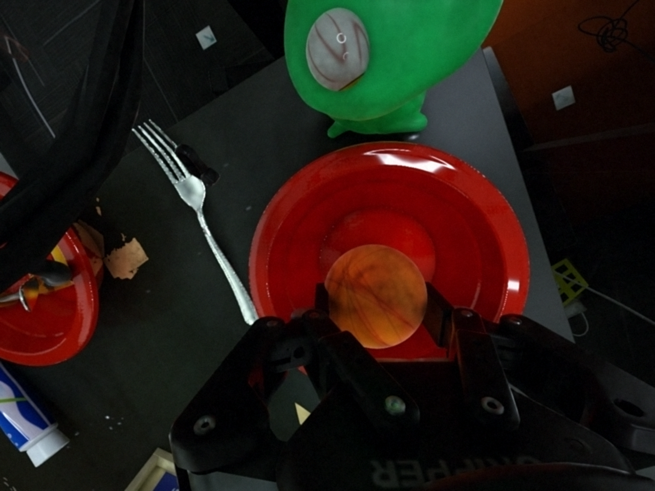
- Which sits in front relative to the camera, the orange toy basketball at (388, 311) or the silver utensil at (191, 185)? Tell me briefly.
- Looks like the orange toy basketball.
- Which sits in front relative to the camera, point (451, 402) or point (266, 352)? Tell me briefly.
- Looks like point (451, 402).
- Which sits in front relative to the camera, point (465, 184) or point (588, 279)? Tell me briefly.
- Looks like point (465, 184).
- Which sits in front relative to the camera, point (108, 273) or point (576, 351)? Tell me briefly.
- Looks like point (576, 351).
